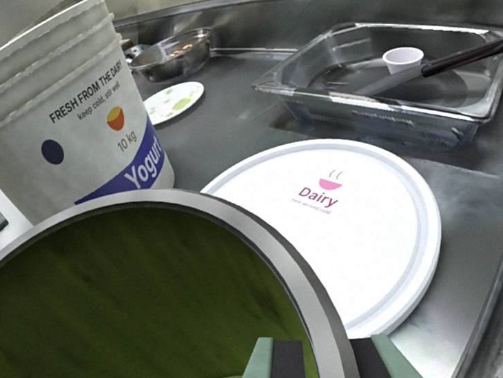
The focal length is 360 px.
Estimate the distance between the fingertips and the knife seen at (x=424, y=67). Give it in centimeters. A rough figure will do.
My estimate: 44 cm.
